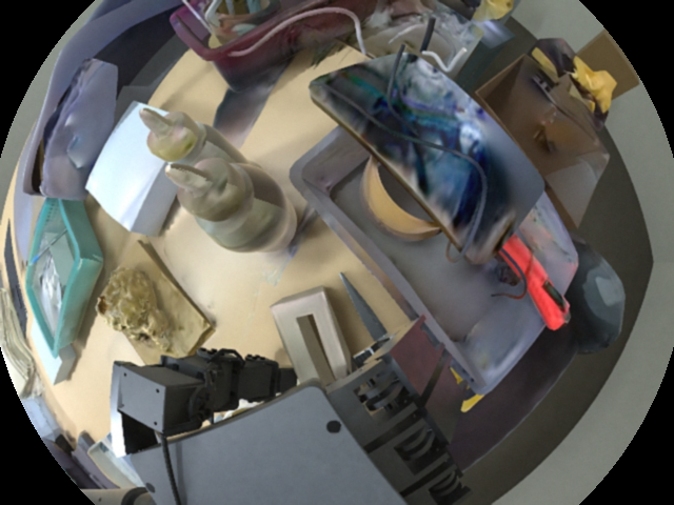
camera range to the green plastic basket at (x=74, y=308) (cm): 19
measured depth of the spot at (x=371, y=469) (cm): 6
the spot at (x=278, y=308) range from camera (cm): 17
